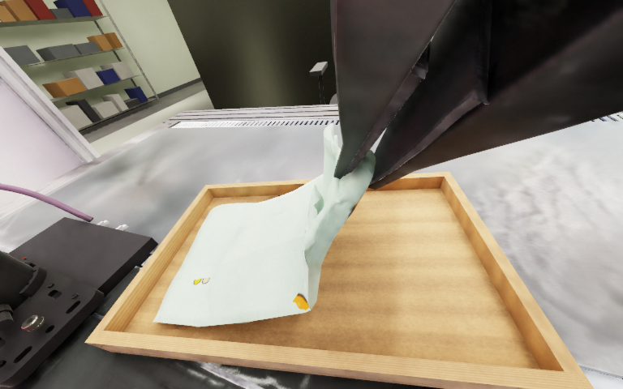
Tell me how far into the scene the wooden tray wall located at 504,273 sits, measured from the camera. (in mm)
143mm

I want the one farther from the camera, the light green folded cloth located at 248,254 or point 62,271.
point 62,271

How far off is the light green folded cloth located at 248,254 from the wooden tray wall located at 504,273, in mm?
183mm

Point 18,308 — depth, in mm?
190mm

